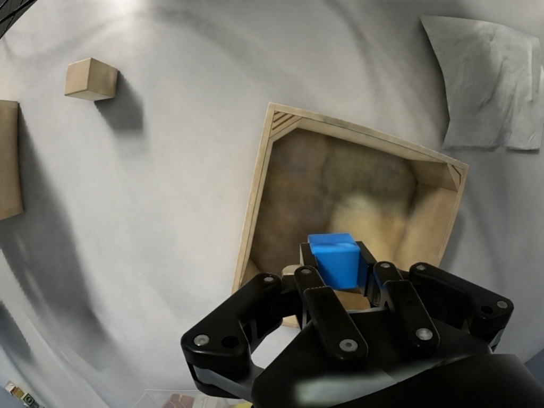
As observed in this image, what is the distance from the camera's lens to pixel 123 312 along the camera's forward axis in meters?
0.233

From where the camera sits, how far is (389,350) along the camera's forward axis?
0.068 m

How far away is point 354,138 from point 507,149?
0.184 metres

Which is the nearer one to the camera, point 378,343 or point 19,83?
point 378,343

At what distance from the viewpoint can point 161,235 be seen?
21.2 centimetres

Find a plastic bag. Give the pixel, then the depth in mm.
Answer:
(494, 104), 168 mm

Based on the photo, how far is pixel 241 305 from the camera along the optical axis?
3.77 inches

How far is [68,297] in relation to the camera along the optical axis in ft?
0.775

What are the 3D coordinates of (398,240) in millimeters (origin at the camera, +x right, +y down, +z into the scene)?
(107, 31, 200)

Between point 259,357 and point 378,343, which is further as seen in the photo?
point 259,357

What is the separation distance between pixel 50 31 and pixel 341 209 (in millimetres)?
376

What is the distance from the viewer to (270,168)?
192 mm

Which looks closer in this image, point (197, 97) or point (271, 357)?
point (197, 97)

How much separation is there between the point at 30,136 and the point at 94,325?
24.0 cm

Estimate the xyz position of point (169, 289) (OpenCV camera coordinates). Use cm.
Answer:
(-9.8, 8.1, 22.3)

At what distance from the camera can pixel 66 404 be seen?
1.017 feet

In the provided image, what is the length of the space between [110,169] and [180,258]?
105mm

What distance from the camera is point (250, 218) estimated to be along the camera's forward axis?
0.142 meters
